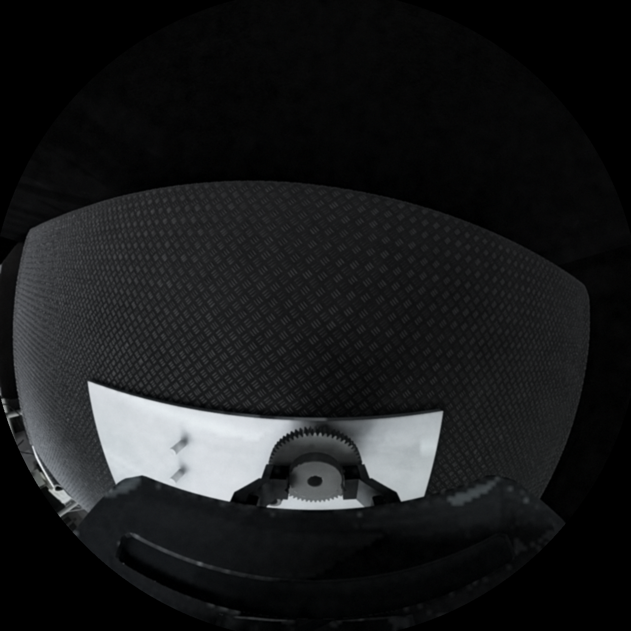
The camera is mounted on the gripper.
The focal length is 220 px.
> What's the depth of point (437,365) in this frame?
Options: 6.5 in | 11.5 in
6.5 in
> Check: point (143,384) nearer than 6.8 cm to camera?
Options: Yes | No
No
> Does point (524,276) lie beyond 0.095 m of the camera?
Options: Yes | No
Yes
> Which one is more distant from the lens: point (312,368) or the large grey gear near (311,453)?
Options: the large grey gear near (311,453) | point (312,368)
point (312,368)
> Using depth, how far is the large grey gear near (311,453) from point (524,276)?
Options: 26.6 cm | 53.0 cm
26.6 cm
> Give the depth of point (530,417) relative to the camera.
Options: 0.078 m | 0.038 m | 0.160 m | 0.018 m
0.160 m
